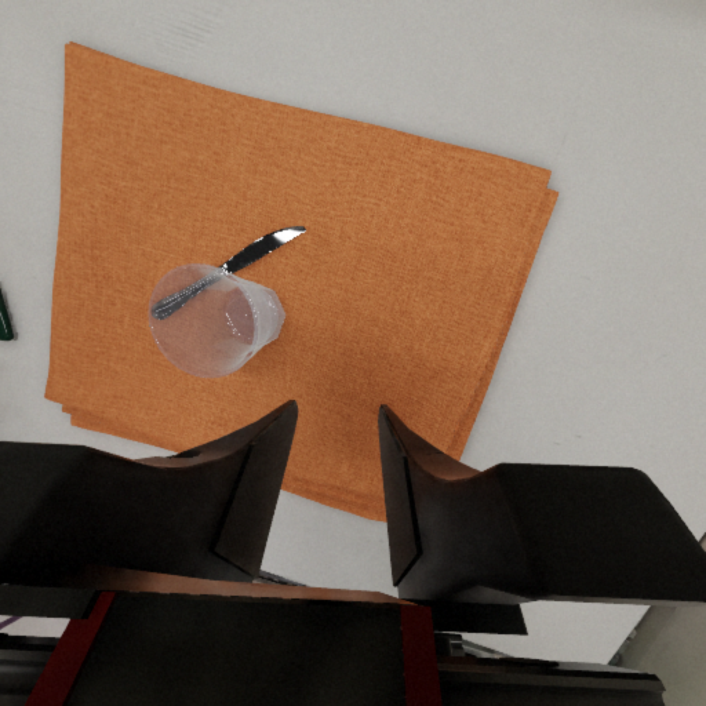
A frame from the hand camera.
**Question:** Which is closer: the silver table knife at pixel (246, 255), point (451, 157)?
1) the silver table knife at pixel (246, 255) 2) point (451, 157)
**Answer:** 2

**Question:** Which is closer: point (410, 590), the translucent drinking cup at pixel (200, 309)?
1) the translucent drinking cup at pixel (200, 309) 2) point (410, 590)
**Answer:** 2

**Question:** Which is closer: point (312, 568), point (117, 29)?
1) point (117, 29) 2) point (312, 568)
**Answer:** 1

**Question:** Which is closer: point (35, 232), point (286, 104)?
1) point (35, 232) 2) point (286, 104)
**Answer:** 2

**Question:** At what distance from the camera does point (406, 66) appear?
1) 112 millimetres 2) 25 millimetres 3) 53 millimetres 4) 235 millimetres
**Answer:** 4

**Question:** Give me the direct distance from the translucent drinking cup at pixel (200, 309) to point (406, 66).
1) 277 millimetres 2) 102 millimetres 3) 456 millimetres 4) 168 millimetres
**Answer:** 1

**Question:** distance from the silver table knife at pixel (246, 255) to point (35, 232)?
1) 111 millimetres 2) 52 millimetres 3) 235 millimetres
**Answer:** 3

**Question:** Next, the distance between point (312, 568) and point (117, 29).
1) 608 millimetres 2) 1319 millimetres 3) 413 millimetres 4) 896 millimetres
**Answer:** 1

